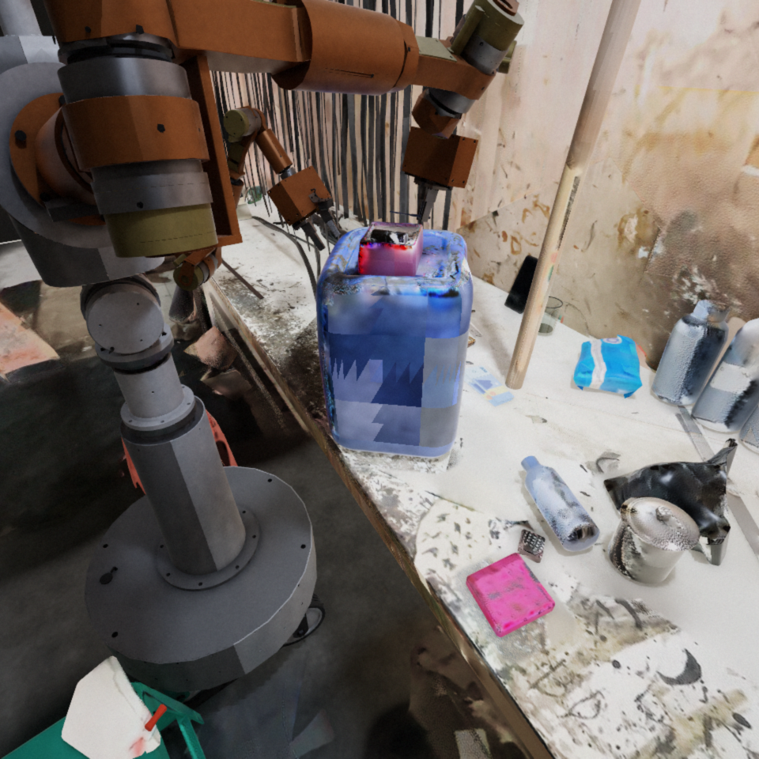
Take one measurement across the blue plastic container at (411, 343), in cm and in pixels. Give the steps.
Real size ≈ 23.5 cm
Edges: (317, 331), (467, 347)
Size in the image = √((467 - 317)² + (347 - 331)²) = 151 px
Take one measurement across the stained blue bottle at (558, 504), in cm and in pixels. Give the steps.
Real size ≈ 17.0 cm
Edges: (527, 457), (587, 547)
Size in the image = √((587 - 527)² + (547 - 457)²) = 108 px
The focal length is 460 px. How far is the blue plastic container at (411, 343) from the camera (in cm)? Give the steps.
Depth = focal length × real size / size in the image = 460 × 23.5 / 151 = 71.6 cm
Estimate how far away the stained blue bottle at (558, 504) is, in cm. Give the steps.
Depth = focal length × real size / size in the image = 460 × 17.0 / 108 = 72.4 cm
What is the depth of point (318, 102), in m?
1.138
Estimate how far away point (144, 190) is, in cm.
30.0
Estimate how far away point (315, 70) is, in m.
0.381
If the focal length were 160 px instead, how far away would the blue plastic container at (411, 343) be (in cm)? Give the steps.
Depth = focal length × real size / size in the image = 160 × 23.5 / 151 = 24.9 cm
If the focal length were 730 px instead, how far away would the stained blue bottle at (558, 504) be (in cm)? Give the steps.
Depth = focal length × real size / size in the image = 730 × 17.0 / 108 = 114.9 cm
